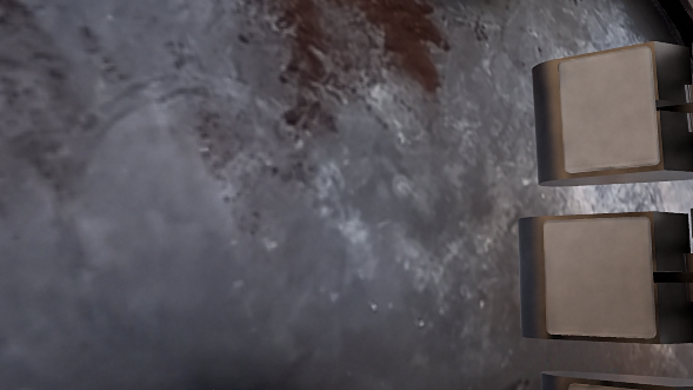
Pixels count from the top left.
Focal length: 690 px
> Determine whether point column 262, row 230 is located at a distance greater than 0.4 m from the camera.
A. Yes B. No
B
